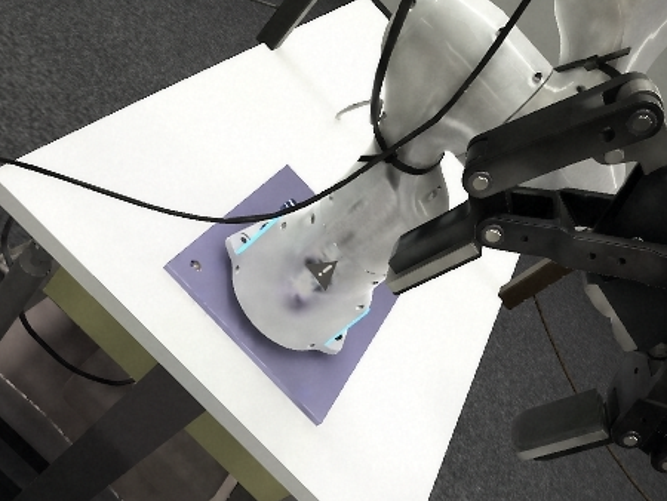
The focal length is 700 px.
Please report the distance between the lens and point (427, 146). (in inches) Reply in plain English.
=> In this image, the depth of point (427, 146) is roughly 24.4 in.
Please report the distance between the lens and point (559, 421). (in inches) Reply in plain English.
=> In this image, the depth of point (559, 421) is roughly 10.9 in.
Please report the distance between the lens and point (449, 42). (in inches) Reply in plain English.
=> In this image, the depth of point (449, 42) is roughly 22.5 in.
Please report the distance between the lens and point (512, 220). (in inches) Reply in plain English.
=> In this image, the depth of point (512, 220) is roughly 8.9 in.
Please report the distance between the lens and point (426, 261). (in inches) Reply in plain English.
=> In this image, the depth of point (426, 261) is roughly 9.6 in.
